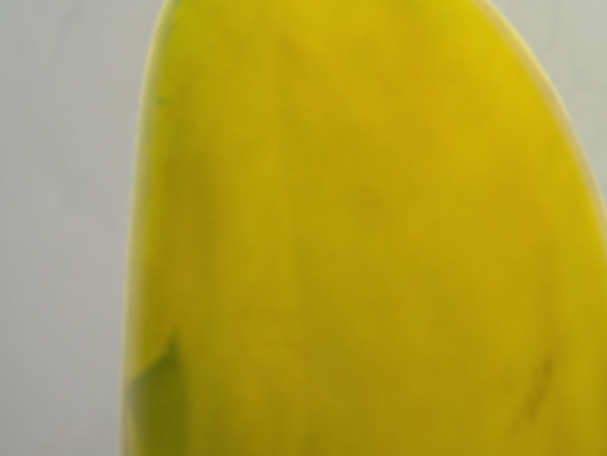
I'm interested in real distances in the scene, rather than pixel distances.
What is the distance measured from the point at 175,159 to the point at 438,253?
0.075 feet

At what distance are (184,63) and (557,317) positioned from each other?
37mm

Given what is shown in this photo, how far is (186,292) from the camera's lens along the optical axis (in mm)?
64

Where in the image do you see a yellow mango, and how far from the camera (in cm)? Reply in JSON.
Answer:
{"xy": [454, 333], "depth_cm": 5.8}

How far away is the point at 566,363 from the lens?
0.202 ft

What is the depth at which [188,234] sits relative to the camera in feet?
0.21

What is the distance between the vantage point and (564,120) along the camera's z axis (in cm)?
6.7

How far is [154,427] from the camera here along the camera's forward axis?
0.07 m

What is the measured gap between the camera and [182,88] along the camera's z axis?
0.204ft

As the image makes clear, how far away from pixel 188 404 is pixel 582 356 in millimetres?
33

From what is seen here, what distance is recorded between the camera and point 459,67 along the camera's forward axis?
5.8cm

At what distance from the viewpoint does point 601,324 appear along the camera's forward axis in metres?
0.06

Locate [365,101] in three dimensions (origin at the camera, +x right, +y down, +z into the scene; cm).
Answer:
(0.5, -1.0, 5.6)

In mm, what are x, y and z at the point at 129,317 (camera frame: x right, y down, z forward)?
(-16, 8, 73)

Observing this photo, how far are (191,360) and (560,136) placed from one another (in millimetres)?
37
